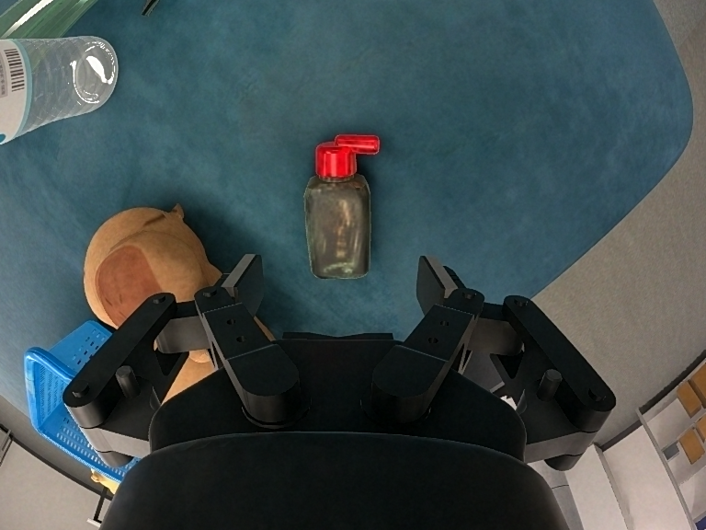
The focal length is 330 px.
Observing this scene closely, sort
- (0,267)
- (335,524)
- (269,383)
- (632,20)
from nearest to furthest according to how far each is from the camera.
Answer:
(335,524) < (269,383) < (632,20) < (0,267)

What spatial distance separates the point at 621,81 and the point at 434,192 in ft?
0.690

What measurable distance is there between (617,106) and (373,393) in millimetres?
315

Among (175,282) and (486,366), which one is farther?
(486,366)

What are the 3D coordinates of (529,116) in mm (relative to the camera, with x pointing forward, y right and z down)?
(211, 138, -116)

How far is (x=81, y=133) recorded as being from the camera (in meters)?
0.202

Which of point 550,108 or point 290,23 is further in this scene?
point 550,108

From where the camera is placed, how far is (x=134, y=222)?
0.637 feet

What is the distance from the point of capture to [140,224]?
0.195m

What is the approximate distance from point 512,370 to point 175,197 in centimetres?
26.5

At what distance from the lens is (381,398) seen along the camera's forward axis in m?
0.058

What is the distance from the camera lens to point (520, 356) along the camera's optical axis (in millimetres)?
106

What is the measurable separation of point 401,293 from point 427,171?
4.57 inches

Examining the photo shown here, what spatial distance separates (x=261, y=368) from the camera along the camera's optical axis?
0.062 metres

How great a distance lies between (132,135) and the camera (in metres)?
0.210

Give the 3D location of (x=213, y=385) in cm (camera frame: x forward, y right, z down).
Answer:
(6.7, -3.2, 2.8)

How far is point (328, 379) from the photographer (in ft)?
0.235
